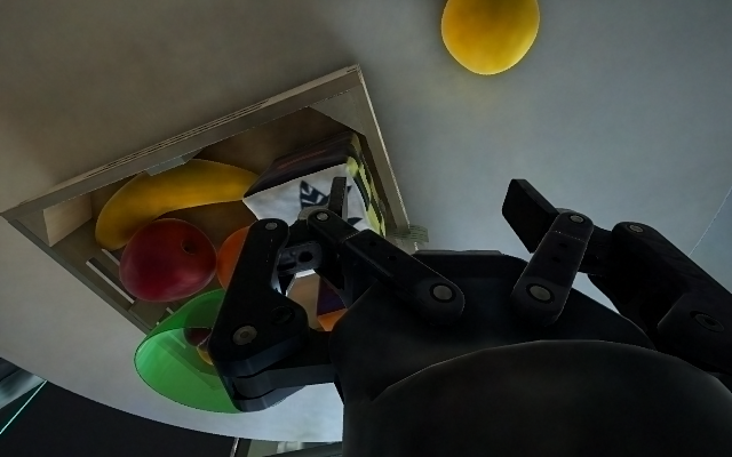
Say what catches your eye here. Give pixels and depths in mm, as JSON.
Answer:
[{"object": "red apple", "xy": [174, 247], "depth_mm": 252}]

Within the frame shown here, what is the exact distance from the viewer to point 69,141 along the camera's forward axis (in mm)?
255

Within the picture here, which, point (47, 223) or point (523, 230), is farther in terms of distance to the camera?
point (47, 223)

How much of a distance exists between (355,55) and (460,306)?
0.703ft

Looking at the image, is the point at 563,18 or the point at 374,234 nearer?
the point at 374,234

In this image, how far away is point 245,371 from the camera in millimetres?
71

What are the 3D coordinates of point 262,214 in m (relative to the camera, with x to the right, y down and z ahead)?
(-0.070, -0.010, 0.201)

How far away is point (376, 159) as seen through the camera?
0.214 meters

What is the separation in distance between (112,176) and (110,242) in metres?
0.089

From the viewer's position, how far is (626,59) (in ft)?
0.754

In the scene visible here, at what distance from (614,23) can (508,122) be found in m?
0.092

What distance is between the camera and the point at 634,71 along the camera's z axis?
9.23 inches

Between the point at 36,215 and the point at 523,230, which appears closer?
the point at 523,230

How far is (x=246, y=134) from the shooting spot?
0.250 m

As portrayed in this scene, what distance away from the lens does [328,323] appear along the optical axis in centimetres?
26.7

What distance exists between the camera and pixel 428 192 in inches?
11.41

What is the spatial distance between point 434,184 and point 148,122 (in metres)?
0.254

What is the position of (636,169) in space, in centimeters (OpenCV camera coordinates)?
(25.5, -5.6, 28.1)
